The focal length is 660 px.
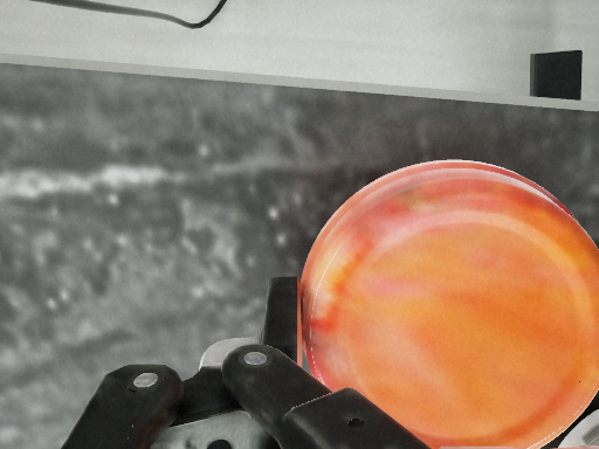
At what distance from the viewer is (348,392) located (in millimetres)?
98

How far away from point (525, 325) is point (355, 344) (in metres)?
0.039

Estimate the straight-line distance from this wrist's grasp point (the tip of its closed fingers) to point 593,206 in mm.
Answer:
53

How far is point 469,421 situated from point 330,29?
1.024 metres

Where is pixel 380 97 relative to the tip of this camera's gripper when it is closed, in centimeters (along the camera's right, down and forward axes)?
(-1.5, -5.2, 0.7)

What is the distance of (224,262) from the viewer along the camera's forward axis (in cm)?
19.0

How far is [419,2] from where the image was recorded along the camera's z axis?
109.2cm

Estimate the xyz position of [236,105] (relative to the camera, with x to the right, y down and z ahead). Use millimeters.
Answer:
(-17, -32, 177)

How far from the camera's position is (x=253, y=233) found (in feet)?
0.615

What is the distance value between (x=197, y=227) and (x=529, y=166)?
94 mm

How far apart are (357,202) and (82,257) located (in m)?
0.085

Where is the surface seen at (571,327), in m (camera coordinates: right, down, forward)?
(0.062, 0.023, 0.148)

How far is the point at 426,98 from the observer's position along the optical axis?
6.93 inches

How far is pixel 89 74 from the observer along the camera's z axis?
176 millimetres

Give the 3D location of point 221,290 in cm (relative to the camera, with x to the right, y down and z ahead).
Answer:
(-2.3, 1.9, 19.3)

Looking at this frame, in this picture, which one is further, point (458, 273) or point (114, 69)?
point (114, 69)

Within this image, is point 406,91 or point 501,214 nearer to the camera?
point 501,214

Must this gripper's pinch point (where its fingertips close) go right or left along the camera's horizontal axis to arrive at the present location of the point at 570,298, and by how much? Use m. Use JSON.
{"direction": "right", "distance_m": 0.023}

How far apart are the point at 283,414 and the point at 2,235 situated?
0.125 metres

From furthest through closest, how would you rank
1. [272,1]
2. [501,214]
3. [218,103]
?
[272,1], [218,103], [501,214]

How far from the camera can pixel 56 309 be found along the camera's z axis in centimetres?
19.5

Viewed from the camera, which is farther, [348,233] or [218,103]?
[218,103]

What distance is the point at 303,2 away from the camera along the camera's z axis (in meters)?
1.095

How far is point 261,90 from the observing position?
0.578 feet

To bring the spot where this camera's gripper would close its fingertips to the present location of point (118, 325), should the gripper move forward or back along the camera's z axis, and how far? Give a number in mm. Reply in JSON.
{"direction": "forward", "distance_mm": 27}

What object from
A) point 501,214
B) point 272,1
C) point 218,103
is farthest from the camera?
point 272,1

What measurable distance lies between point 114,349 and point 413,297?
99mm
